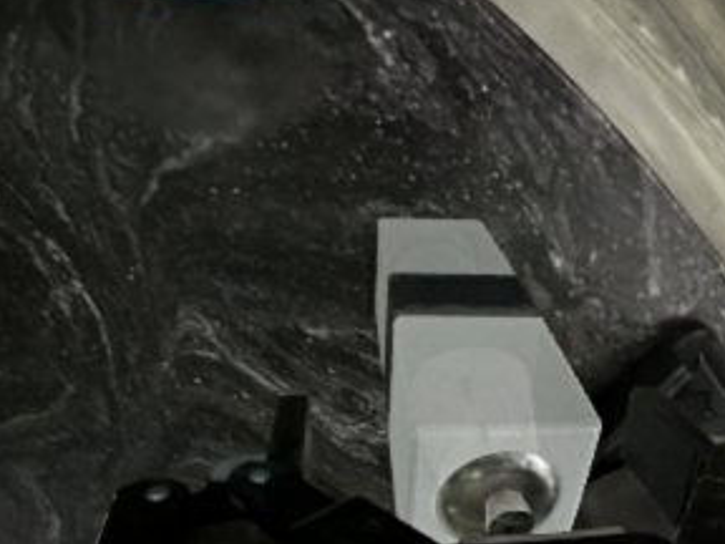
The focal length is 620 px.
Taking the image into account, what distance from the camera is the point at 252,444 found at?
31.8cm

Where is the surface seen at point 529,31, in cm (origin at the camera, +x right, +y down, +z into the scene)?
(30.1, -43.8, 104.7)

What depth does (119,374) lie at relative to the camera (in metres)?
0.30

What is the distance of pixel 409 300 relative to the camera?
19.3cm

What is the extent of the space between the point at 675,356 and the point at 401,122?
17.4 cm

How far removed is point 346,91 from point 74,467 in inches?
10.07

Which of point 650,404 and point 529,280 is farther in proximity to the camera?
point 529,280

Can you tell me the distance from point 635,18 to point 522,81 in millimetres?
986

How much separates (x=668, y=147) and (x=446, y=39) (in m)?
1.07

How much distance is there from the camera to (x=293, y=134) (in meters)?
0.26

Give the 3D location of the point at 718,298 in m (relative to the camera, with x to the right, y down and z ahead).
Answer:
(0.188, 0.009, 0.292)

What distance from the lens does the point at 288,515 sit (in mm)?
96

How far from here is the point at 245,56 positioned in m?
0.24

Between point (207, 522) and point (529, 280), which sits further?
point (529, 280)

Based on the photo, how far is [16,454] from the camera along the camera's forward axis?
31.9 cm

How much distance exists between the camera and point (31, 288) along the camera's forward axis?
278 millimetres

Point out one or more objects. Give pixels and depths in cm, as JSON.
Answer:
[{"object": "salt mill", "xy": [446, 368], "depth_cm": 15.7}]

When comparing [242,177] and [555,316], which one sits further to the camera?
[555,316]
